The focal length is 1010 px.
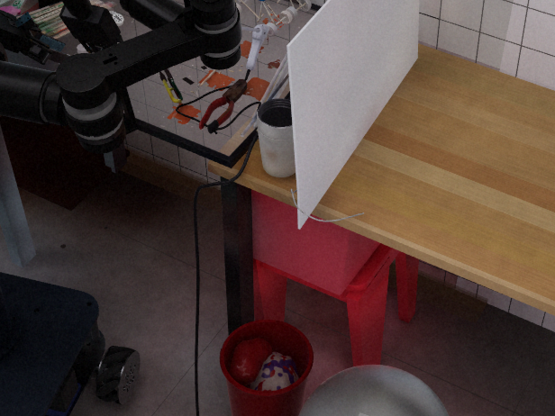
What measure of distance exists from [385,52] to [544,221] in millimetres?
489

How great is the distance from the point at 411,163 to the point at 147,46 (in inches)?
25.29

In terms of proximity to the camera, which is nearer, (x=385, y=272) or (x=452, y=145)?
(x=452, y=145)

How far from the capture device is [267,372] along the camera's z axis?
2360mm

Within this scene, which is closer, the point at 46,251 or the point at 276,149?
the point at 276,149

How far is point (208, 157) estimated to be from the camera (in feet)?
6.81

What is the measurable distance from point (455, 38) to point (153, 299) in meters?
1.12

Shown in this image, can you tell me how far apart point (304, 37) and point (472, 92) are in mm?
663

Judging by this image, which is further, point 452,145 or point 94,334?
point 94,334

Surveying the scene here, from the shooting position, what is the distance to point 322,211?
1.98 m

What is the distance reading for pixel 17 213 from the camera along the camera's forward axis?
2.78 meters

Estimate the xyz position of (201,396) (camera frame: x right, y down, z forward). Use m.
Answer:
(-0.196, 0.487, 2.603)

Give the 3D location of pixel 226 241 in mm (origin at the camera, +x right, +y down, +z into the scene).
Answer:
(-112, 75, 2236)

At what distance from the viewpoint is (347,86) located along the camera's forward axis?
6.426 ft

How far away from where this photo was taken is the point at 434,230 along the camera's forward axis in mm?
1938

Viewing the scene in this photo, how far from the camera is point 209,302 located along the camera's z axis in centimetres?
282.5

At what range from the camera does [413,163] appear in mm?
2075
